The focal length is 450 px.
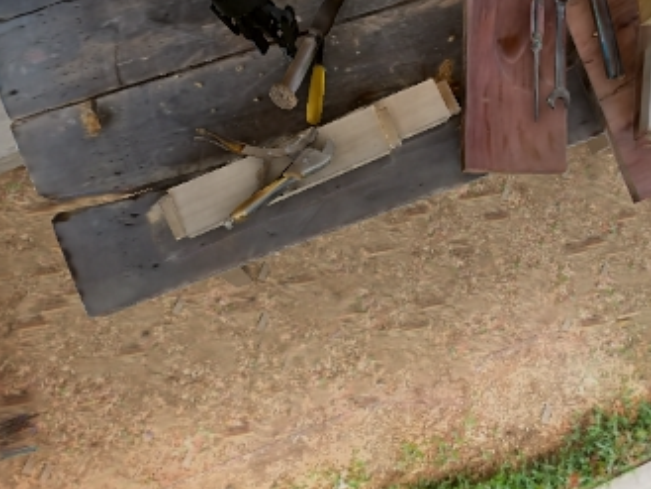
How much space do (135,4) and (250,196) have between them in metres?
0.421

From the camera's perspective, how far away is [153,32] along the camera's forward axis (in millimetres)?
859

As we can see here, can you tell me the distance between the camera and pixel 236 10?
25.22 inches

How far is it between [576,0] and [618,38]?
10.9cm

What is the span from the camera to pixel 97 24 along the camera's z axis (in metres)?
0.854

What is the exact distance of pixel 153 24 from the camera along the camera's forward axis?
0.861 m

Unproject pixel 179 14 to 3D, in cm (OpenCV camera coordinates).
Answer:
(-25.8, -40.5, 86.8)

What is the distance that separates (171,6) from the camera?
870 mm

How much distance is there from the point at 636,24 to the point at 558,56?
204 mm

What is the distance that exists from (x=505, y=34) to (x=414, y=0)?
18.9cm

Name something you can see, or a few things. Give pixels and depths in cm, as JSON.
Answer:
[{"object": "large red wood board", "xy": [650, 171], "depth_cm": 85.1}, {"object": "small red wood board", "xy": [489, 62], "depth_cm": 85.6}, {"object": "wood handled chisel", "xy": [323, 14], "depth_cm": 86.6}]

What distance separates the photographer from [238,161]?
0.774 metres

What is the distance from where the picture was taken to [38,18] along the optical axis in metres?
0.849

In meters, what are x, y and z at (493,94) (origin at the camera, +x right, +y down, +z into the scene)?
(0.313, -0.271, 0.845)

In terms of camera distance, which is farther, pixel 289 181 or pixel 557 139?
pixel 557 139

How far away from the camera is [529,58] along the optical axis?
85.8cm

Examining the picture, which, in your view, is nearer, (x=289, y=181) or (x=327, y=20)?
(x=289, y=181)
